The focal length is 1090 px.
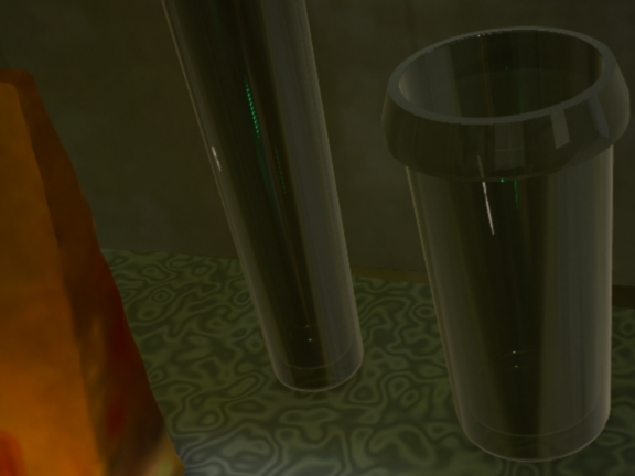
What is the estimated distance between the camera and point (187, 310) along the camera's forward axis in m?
0.51

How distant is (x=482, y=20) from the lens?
0.42 meters

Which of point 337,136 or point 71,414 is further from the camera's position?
point 337,136

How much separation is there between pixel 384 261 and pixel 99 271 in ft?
0.65

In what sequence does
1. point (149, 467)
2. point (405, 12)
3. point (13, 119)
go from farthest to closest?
point (405, 12) → point (149, 467) → point (13, 119)

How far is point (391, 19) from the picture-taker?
43.6 cm

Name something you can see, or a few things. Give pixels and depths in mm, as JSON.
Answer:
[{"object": "tall glass", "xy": [271, 206], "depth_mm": 391}, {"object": "glass container", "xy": [503, 154], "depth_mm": 309}]

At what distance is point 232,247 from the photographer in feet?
1.77

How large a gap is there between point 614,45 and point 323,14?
118 millimetres

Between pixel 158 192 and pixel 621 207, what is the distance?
22.3 centimetres

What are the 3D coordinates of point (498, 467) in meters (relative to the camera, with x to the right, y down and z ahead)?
(0.065, 0.082, 0.389)

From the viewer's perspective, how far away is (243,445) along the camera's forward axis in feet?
1.39

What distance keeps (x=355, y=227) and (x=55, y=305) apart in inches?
8.21

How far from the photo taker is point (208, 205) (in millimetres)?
529

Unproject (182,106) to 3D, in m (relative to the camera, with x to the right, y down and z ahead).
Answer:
(-0.062, -0.060, 0.502)

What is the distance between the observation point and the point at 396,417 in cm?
42.1

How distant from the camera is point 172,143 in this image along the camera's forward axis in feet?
1.69

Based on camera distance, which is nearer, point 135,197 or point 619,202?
point 619,202
